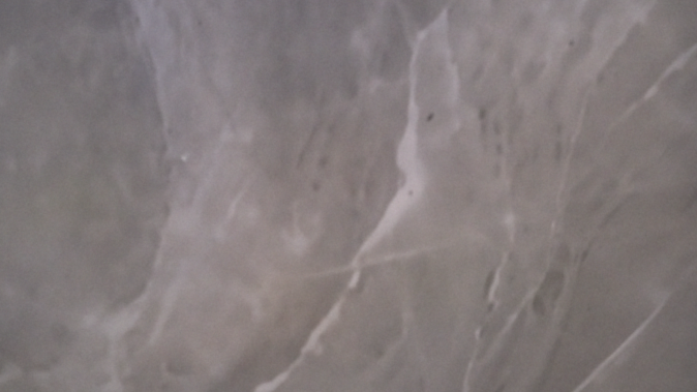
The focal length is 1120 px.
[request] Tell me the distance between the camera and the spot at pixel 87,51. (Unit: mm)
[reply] 227
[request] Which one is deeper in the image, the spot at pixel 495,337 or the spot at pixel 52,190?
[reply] spot at pixel 495,337
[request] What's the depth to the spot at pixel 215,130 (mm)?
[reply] 240
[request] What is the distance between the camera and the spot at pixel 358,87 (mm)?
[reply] 240
